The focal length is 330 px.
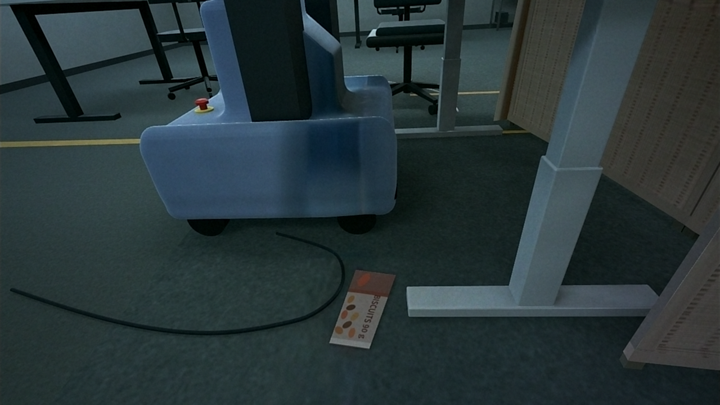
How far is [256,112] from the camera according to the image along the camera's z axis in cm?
89.5

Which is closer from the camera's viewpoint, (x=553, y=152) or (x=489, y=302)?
(x=553, y=152)

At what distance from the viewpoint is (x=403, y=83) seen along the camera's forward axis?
2.18m

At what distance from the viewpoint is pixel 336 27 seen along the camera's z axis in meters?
1.28

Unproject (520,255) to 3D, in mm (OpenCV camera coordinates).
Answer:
(346, 114, 718)

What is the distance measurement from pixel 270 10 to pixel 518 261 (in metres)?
0.79

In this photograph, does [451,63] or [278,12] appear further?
[451,63]

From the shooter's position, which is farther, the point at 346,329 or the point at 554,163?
the point at 346,329

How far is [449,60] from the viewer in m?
1.51

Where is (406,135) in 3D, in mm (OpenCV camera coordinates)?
(238, -342, 1705)

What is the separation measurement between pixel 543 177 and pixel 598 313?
0.37 metres

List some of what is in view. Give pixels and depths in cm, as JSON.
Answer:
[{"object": "office chair", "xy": [432, 30], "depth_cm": 181.9}]

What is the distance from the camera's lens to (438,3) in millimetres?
2145

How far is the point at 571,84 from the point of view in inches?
20.44

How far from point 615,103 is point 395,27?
1.58 m

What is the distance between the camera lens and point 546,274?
2.257 feet

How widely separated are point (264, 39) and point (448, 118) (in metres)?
1.09

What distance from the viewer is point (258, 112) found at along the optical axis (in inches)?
35.21
